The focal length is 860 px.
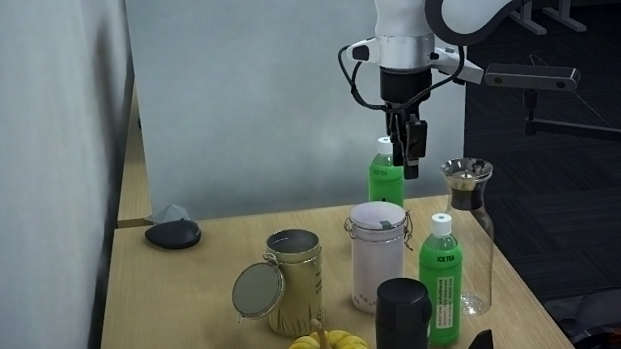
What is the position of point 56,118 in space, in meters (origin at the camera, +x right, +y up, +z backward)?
(-0.413, 0.091, -1.397)

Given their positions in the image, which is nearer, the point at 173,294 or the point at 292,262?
the point at 292,262

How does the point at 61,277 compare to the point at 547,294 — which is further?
the point at 547,294

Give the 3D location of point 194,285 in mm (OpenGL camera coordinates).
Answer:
(-209, -200, -1551)

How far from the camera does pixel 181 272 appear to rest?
5.235 feet

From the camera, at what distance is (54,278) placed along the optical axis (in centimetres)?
123.8

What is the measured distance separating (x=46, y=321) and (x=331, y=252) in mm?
634

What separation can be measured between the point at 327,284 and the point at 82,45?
0.766 m

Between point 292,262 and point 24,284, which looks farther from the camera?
point 292,262

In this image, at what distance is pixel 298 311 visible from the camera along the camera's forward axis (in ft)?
4.486

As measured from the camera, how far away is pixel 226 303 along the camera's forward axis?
149.1 centimetres

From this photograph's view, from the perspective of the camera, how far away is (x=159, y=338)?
1399mm

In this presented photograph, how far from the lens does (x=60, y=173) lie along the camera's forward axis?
1.382 meters

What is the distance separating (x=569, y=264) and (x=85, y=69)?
6.614 feet

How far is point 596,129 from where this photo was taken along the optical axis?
5.288 ft

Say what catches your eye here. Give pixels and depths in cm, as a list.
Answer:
- beige canister (289, 279): 134.5 cm
- black mouse (175, 232): 168.1 cm
- white canister (374, 253): 139.5 cm

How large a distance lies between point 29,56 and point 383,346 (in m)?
0.634

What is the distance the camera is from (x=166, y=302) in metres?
1.501
